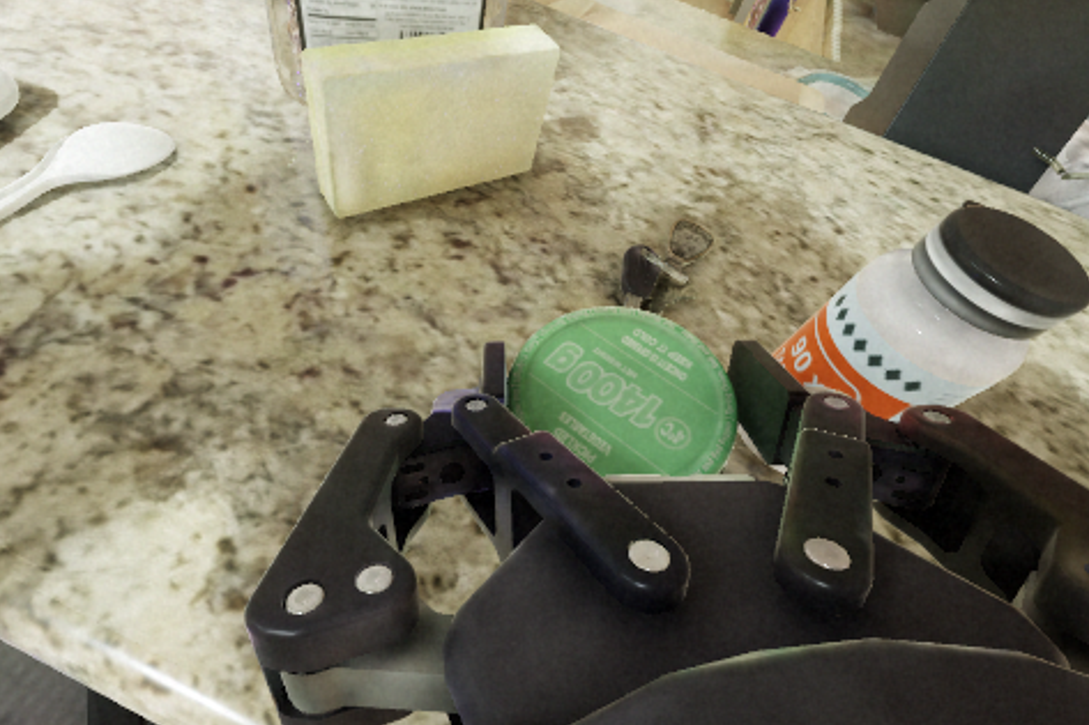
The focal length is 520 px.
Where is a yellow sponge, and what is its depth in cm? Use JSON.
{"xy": [461, 95], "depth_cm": 23.0}
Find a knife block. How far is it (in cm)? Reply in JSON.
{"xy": [1011, 31], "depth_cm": 40.0}
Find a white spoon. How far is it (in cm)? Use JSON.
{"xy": [81, 153], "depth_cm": 22.4}
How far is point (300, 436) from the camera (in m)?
0.186
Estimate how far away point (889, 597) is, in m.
0.074
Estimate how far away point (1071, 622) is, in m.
0.074
